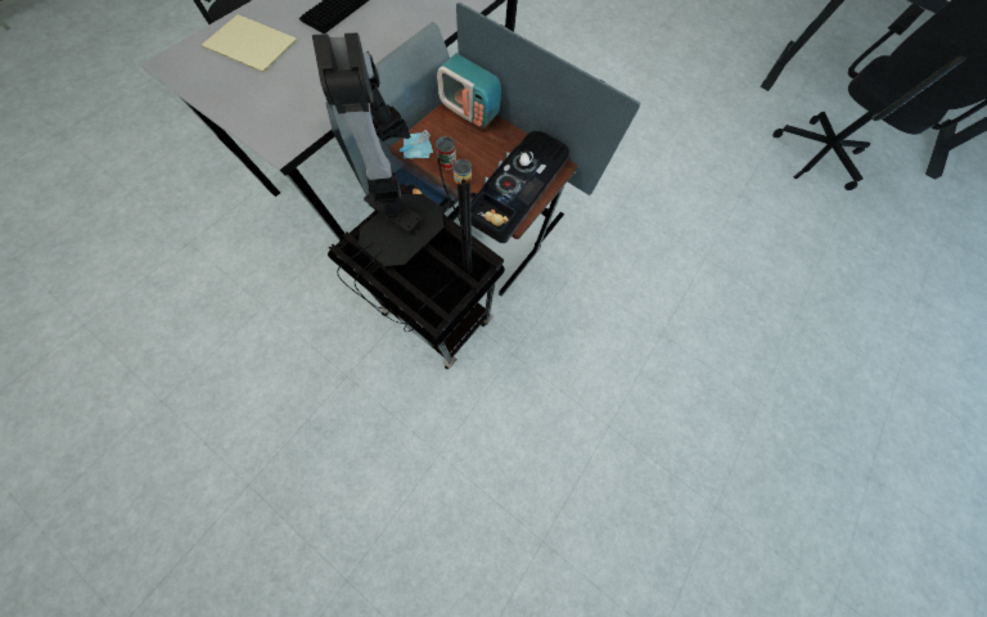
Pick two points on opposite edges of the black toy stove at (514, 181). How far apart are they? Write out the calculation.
True size ≈ 18.3 cm
Edge pixels: (497, 169), (538, 199)
Apparent size = √((538 - 497)² + (199 - 169)²) = 51 px
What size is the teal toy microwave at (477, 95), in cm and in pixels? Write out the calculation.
True size ≈ 24.7 cm
Edge pixels: (438, 72), (499, 109)
Apparent size = √((499 - 438)² + (109 - 72)²) = 71 px
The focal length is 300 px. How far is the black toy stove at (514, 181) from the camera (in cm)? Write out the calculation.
Distance from the camera = focal length × true size / apparent size = 300 × 18.3 / 51 = 107.6 cm
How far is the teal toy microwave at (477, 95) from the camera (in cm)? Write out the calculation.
Distance from the camera = focal length × true size / apparent size = 300 × 24.7 / 71 = 104.4 cm
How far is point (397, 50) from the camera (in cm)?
112.2
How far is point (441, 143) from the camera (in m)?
1.052
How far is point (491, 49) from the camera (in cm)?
101.9
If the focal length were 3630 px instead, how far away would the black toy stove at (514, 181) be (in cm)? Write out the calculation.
Distance from the camera = focal length × true size / apparent size = 3630 × 18.3 / 51 = 1302.5 cm
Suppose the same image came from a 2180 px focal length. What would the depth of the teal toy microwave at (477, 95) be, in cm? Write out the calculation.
Distance from the camera = focal length × true size / apparent size = 2180 × 24.7 / 71 = 758.4 cm
